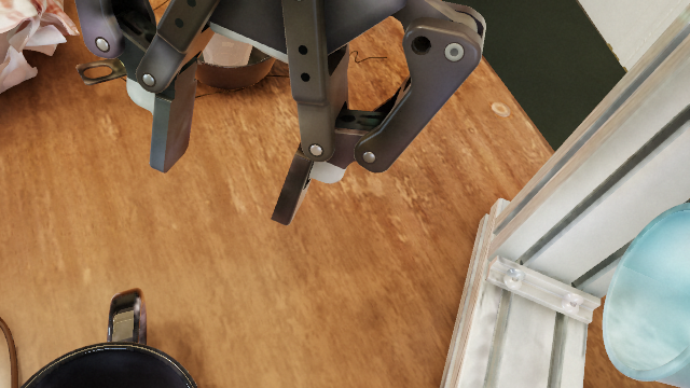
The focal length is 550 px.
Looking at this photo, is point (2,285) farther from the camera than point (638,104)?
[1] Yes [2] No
1
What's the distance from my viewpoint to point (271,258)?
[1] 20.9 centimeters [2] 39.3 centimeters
2
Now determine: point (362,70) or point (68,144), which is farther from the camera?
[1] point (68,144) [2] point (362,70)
2
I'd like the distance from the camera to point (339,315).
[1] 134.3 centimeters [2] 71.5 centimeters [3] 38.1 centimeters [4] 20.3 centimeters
3
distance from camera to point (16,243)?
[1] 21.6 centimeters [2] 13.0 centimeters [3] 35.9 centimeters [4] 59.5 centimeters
3
